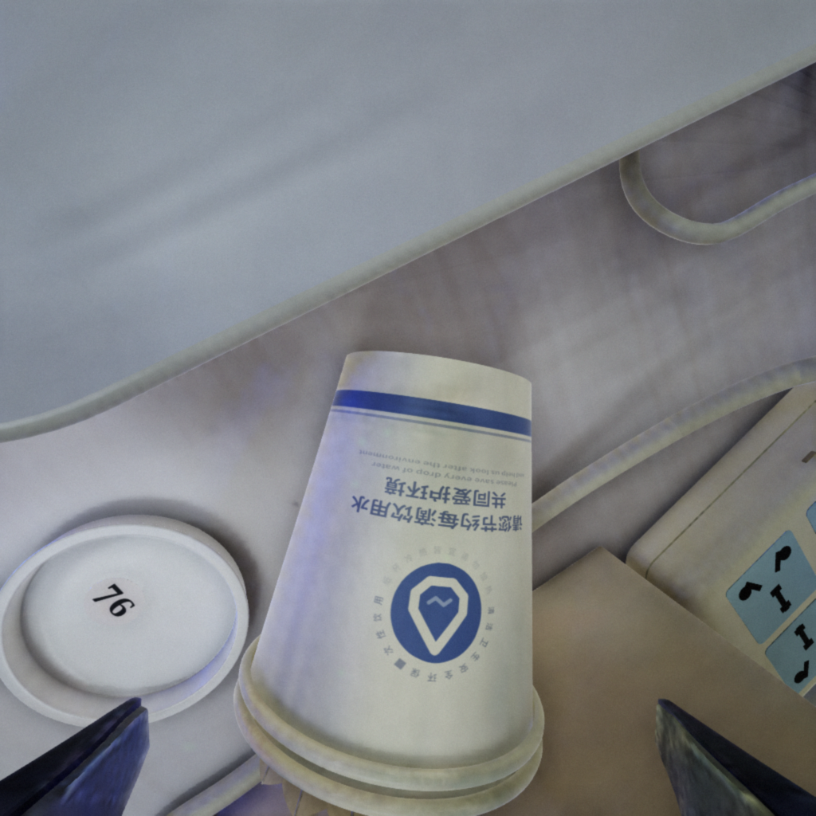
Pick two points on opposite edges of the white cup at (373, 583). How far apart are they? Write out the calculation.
Actual size ~ 5.9 cm
Edges: (276, 583), (532, 583)
Apparent size = 532 - 276 = 256 px
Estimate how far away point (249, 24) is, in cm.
7.0
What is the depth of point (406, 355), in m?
0.102
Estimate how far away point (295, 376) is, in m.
0.140
